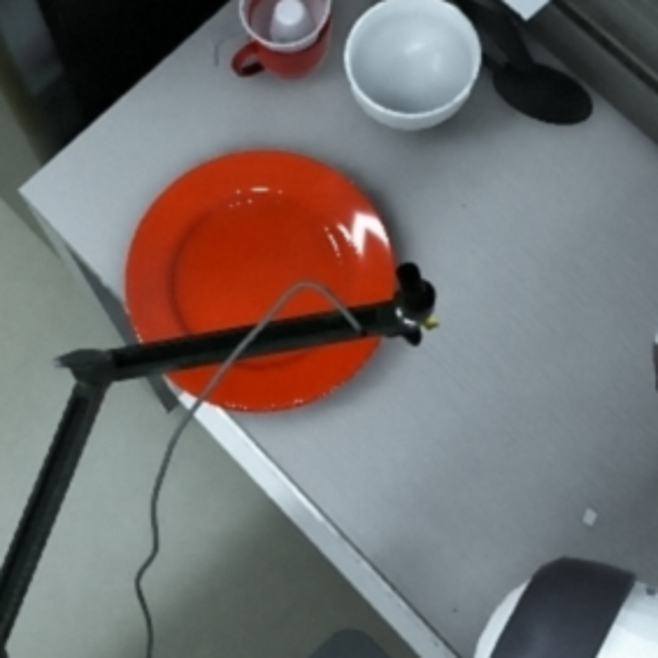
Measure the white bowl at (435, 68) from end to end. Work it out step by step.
True size: about 13.1 cm
Edge pixels: (381, 120), (441, 0)
Size in pixels = sqrt((441 - 381)^2 + (120 - 0)^2) = 134 px
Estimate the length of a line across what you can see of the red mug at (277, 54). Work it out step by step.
True size: about 10.1 cm
Edge pixels: (230, 65), (330, 42)
Size in pixels = sqrt((330 - 230)^2 + (65 - 42)^2) = 103 px
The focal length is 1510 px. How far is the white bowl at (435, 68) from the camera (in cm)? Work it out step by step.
Distance from the camera = focal length * true size / size in pixels = 1510 * 13.1 / 134 = 147.6 cm
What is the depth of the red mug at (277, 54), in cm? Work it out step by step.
Distance from the camera = focal length * true size / size in pixels = 1510 * 10.1 / 103 = 148.1 cm
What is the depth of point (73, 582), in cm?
236.0
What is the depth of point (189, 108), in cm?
154.6
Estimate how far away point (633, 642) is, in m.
0.61
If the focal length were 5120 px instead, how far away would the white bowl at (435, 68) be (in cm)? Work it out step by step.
Distance from the camera = focal length * true size / size in pixels = 5120 * 13.1 / 134 = 500.5 cm
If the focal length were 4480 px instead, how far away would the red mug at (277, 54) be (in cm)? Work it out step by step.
Distance from the camera = focal length * true size / size in pixels = 4480 * 10.1 / 103 = 439.3 cm
